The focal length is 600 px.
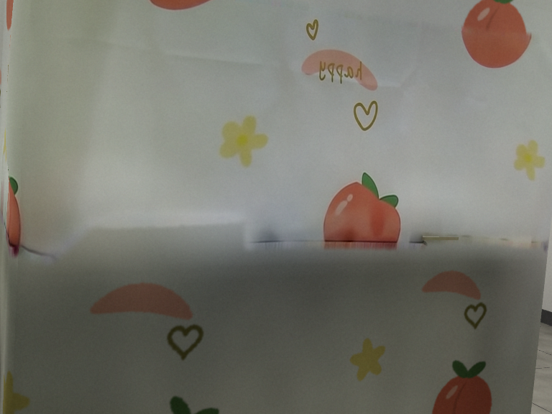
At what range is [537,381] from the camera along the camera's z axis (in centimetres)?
257.0

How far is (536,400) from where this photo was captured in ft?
7.684

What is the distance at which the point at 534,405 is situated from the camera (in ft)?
7.507

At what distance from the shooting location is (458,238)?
3.570ft

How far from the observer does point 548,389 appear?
2481mm
